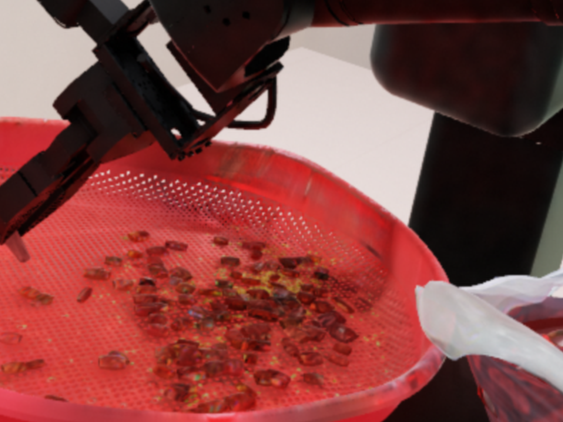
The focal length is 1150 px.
Operator: From this vantage point, how far off is point column 208, row 381?
Robot: Roughly 33.0 inches from the viewpoint.
Operator: In three-dimensional space, how far apart are point column 80, row 207 and point column 431, row 173?
Robot: Looks like 15.5 inches.
Operator: Is point column 368, row 377 nearer than 20 inches to the camera or not?
Robot: no
Operator: Does the camera see point column 264, row 0 at a greater distance than point column 80, row 207?
Robot: no
Operator: How far from the camera would you say point column 559, row 134 is?
Robot: Approximately 43.8 inches.
Operator: Seen from the camera, which is farther off, point column 434, row 348 or point column 431, row 173?
Robot: Farther: point column 431, row 173
